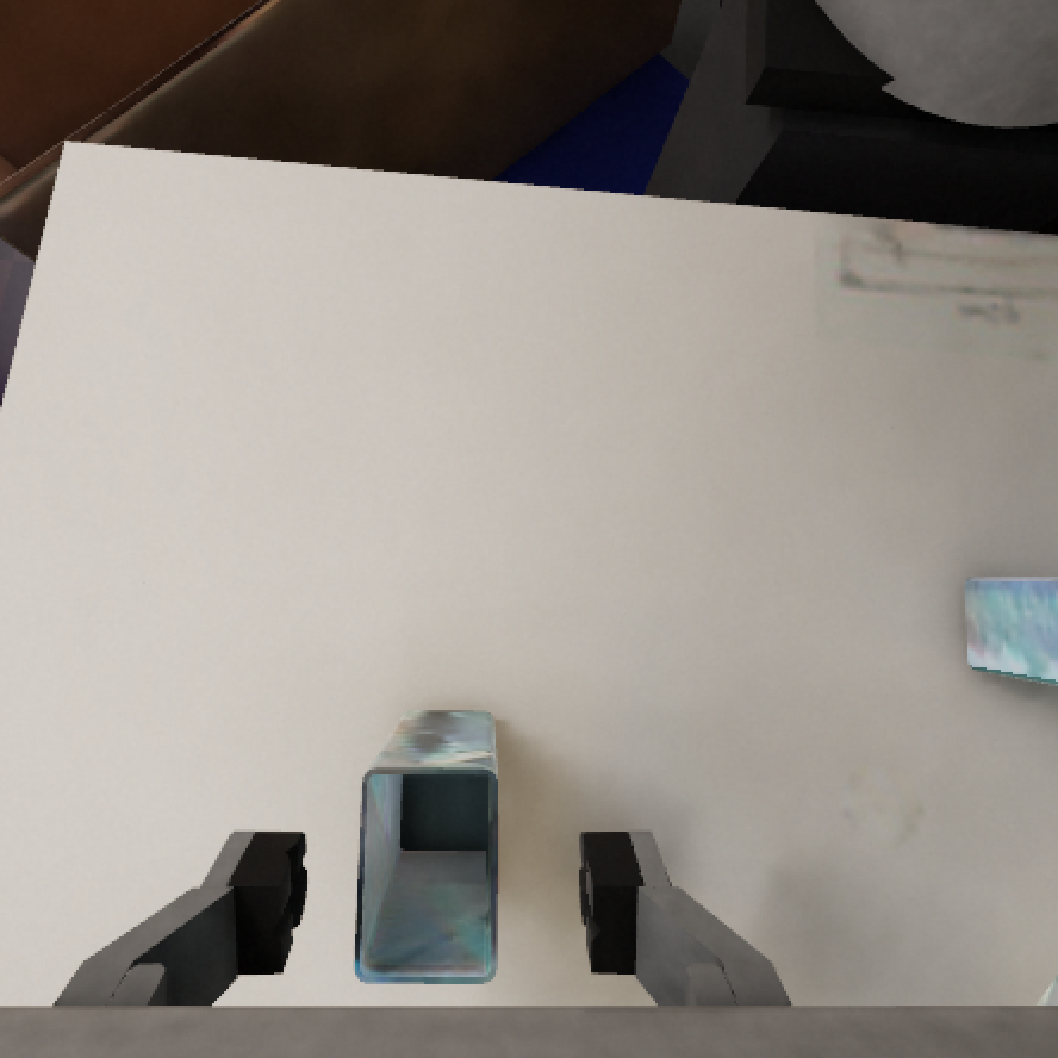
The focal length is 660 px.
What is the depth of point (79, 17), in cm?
60.4
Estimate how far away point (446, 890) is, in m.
0.178
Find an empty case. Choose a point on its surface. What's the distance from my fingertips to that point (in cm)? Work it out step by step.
Where the fingertips would meet: pixel (443, 858), depth ≈ 14.1 cm
Empty case: pixel (439, 861), depth ≈ 19.6 cm
Ahead = object depth - fingertip depth = 19.6 - 14.1 = 5.5 cm
Right of the fingertips ≈ -0.5 cm
Down from the fingertips ≈ 3.6 cm
Distance = sqrt(ahead^2 + right^2 + down^2) = sqrt(5.5^2 + (-0.5)^2 + 3.6^2) = 6.6 cm
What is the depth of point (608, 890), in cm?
12.1
